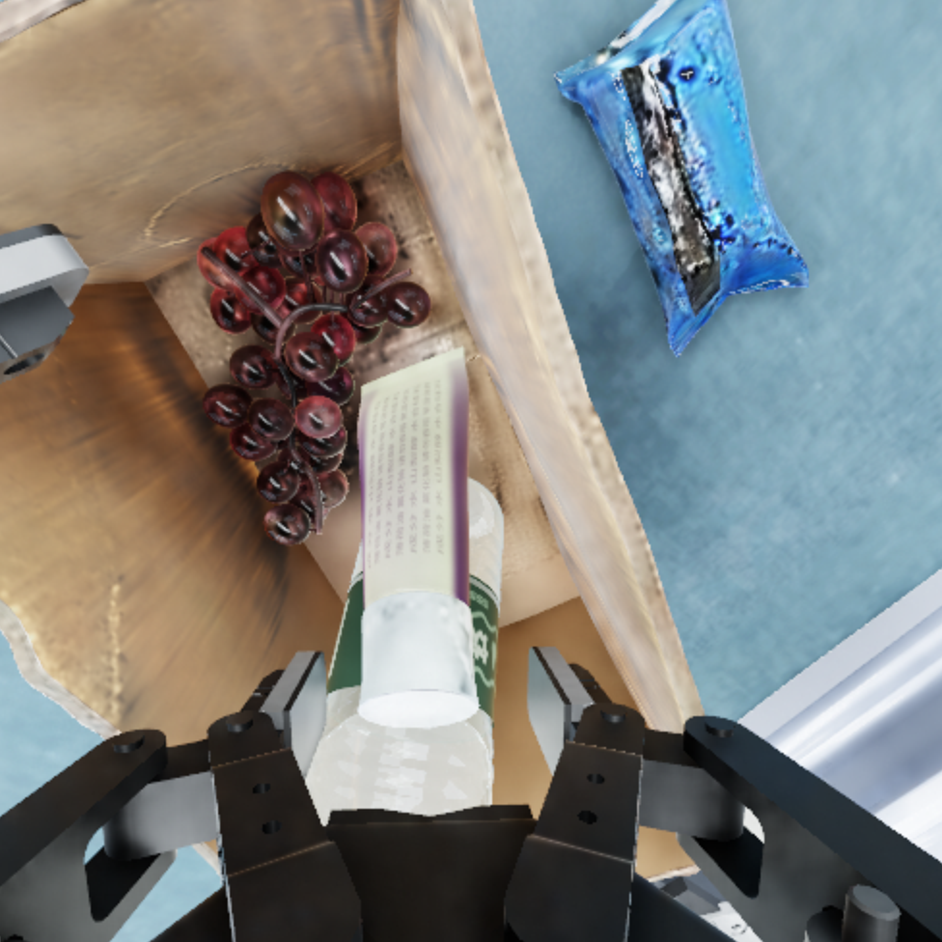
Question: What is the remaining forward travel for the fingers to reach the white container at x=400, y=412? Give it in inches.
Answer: Looks like 3.0 inches.

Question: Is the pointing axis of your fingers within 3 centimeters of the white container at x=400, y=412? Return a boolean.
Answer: false

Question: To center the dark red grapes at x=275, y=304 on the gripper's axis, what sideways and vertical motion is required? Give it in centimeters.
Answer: In the gripper frame, pointing the fingers straight at the dark red grapes at x=275, y=304 calls for a shift of 5.7 centimeters left and 11.9 centimeters up.

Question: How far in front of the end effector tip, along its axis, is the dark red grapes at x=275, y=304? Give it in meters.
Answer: The dark red grapes at x=275, y=304 is 0.078 meters ahead.

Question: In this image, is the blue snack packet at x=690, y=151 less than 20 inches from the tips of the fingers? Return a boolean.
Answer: true

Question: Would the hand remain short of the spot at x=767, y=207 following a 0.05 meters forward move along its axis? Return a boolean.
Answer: true

